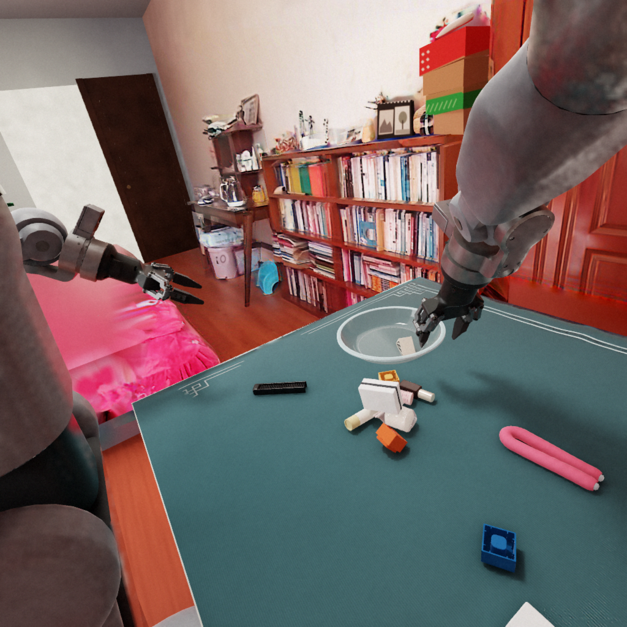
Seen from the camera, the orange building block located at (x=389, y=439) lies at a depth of 53 cm.
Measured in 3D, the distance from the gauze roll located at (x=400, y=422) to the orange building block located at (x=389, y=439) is 4 cm.
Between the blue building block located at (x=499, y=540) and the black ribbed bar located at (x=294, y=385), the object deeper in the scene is the black ribbed bar.
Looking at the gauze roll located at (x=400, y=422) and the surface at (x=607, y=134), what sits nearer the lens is the surface at (x=607, y=134).
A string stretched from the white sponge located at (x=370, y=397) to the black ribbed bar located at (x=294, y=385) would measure 19 cm.
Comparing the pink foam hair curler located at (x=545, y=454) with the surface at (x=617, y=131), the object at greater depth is the pink foam hair curler located at (x=545, y=454).
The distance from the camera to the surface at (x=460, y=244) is 45 cm.
